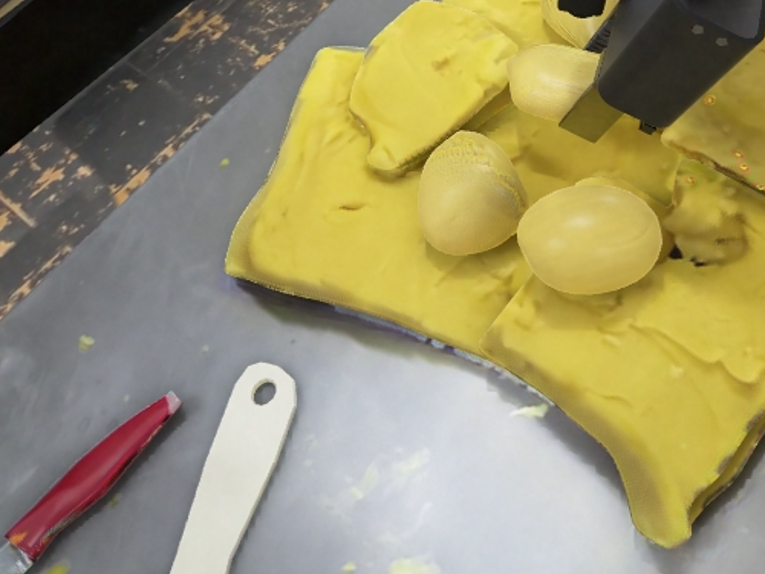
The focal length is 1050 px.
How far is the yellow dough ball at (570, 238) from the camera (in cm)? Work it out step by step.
Actual size ≈ 7.2 cm
Endpoints: (517, 238), (662, 238)
Apparent size = 662 - 517 = 145 px
Depth = focal length × actual size / apparent size = 1050 × 7.2 / 145 = 52.1 cm
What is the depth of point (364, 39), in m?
0.74
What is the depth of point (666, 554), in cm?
50.5
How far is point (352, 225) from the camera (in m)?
0.63
